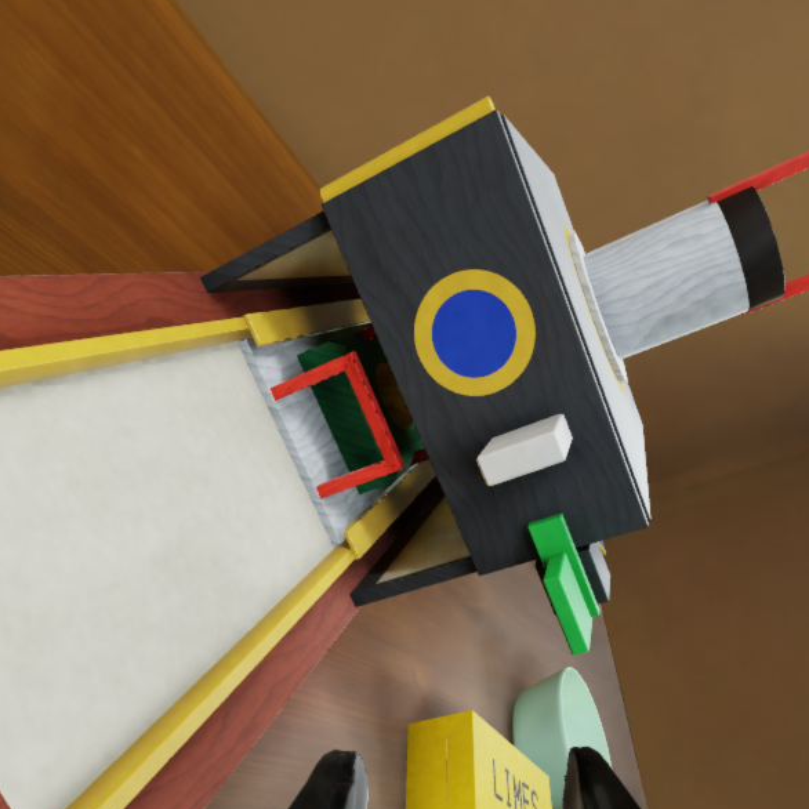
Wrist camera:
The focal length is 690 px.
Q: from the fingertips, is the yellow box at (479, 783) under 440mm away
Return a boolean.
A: true
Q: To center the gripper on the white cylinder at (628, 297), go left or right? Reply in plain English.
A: Relative to my fingers, the white cylinder is on my right.
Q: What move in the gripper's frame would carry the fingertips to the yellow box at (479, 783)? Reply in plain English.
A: The TCP reaches the yellow box at (479, 783) after a tool-frame translation of 17mm right, 213mm down and 172mm forward.
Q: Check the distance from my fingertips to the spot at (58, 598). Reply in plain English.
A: The spot at (58, 598) lies roughly 108mm from the fingertips.
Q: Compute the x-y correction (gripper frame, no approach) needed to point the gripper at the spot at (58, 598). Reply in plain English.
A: In the gripper's frame, pointing the fingers straight at the spot at (58, 598) calls for a shift of 89mm left and 12mm down.
